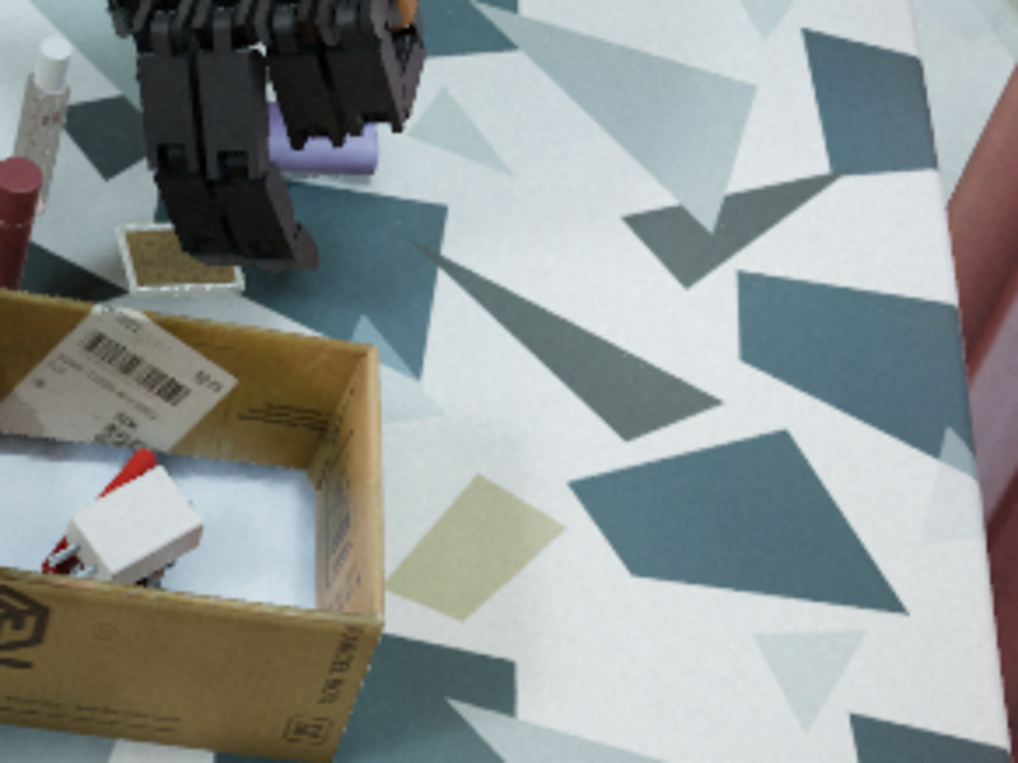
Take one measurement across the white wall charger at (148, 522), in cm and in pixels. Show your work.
Actual size ~ 5.2 cm
Edge pixels: (80, 561), (187, 500)
Apparent size = sqrt((187 - 80)**2 + (561 - 500)**2) = 123 px
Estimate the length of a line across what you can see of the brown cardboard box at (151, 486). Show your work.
Actual size ~ 18.3 cm
Edge pixels: (118, 737), (174, 315)
Apparent size = sqrt((174 - 118)**2 + (737 - 315)**2) = 426 px
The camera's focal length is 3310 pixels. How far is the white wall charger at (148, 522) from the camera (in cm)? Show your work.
Depth = focal length * actual size / apparent size = 3310 * 5.2 / 123 = 139.9 cm
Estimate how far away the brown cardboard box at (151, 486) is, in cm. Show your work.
Depth = focal length * actual size / apparent size = 3310 * 18.3 / 426 = 142.2 cm
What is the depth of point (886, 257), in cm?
172.1
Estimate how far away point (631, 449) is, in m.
1.591
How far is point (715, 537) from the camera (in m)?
1.563
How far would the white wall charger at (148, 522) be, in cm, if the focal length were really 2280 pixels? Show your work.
Depth = focal length * actual size / apparent size = 2280 * 5.2 / 123 = 96.4 cm
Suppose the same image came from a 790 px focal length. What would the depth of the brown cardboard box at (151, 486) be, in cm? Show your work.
Depth = focal length * actual size / apparent size = 790 * 18.3 / 426 = 33.9 cm
